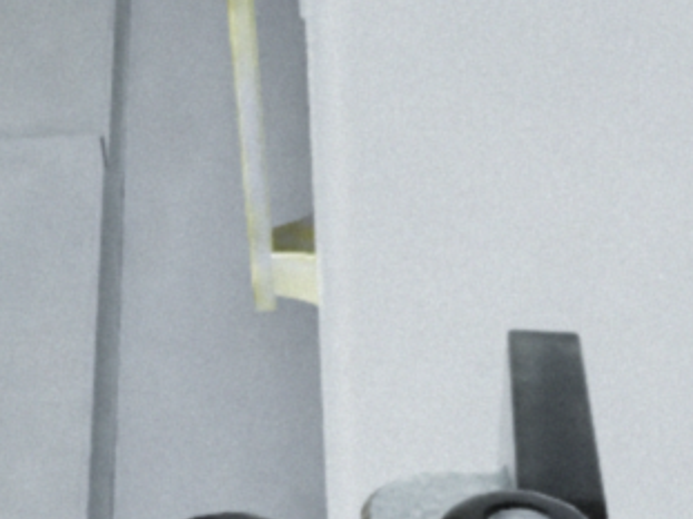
> If I drew a straight line from the point at column 52, row 241 to the brass bar handle at column 293, row 252, how long would it be in m? Answer in JSON.
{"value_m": 0.420}
> Assess if the point at column 544, row 27 is at a larger distance from the camera than the brass bar handle at column 293, row 252. Answer in JSON.
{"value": false}
> how far apart the point at column 633, row 250 and the point at column 148, row 415
Use m. Answer in JSON.
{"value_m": 0.556}
> From the point at column 27, row 319, how far is the point at column 27, row 70 in m? Answer in JSON.
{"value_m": 0.190}
> Looking at this photo, is the point at column 633, row 250 farther from the camera than the point at column 52, row 241? Answer in JSON.
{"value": false}
> Which is the more faraway one, the point at column 27, row 70 or the point at column 27, row 319? Answer in JSON.
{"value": "point at column 27, row 70"}
> Depth reading at the point at column 181, row 308 in m? Answer in JSON.
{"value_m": 0.810}
> What's the as-the-crow-flies distance from the point at column 544, row 27 to the point at column 181, row 308 in m? Answer in JSON.
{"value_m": 0.621}
